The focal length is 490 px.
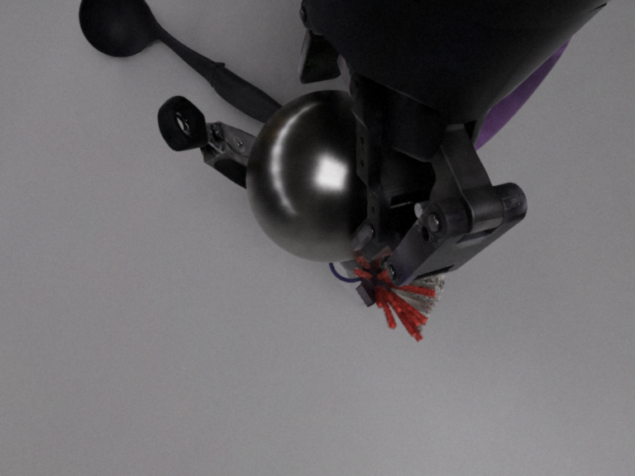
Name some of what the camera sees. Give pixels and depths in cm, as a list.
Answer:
- black ladle (134,33): 65.1 cm

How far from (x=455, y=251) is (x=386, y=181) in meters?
0.039

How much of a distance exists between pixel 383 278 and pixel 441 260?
0.402 feet

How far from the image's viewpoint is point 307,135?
0.724 ft

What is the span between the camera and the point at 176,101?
0.219 metres

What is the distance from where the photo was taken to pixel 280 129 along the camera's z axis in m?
0.227

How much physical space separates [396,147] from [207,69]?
1.634 ft

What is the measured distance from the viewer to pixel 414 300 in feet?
0.946

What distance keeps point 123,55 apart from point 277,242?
1.725 ft

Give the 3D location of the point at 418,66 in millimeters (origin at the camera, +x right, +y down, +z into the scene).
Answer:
(23, -39, 113)

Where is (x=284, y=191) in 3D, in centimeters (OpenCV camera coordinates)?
(-1.5, -2.1, 22.5)

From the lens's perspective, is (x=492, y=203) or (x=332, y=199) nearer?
(x=492, y=203)

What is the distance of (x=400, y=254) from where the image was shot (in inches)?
6.72

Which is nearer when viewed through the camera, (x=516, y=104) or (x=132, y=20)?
(x=516, y=104)

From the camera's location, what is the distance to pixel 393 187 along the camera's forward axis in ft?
0.580

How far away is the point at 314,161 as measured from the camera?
8.61 inches

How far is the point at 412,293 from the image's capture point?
0.968 ft

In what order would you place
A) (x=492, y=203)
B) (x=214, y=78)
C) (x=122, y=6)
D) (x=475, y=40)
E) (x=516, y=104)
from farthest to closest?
(x=122, y=6) > (x=214, y=78) > (x=516, y=104) > (x=492, y=203) > (x=475, y=40)
